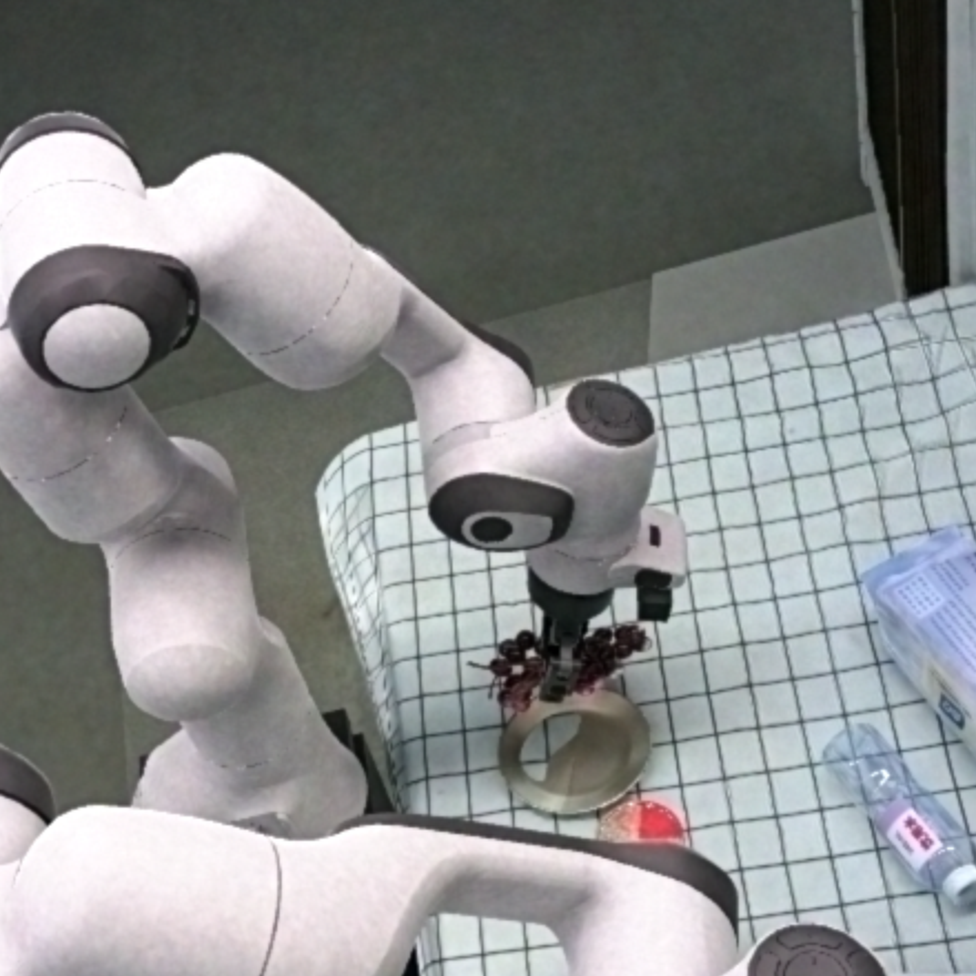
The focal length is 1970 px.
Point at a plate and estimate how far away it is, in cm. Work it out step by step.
Position in the image: (566, 786)
Edge pixels: (497, 763), (651, 740)
Apparent size = √((651 − 497)² + (763 − 740)²) = 156 px
Actual size ≈ 14.0 cm
Distance = focal length × actual size ÷ apparent size = 1970 × 14.0 ÷ 156 = 176.8 cm
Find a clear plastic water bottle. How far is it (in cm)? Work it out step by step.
Position in the image: (930, 821)
Edge pixels: (839, 732), (953, 871)
Apparent size = √((953 − 839)² + (871 − 732)²) = 180 px
Actual size ≈ 15.5 cm
Distance = focal length × actual size ÷ apparent size = 1970 × 15.5 ÷ 180 = 169.6 cm
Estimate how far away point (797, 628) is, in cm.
180.8
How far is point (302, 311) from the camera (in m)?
1.317
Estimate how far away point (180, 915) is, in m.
0.923
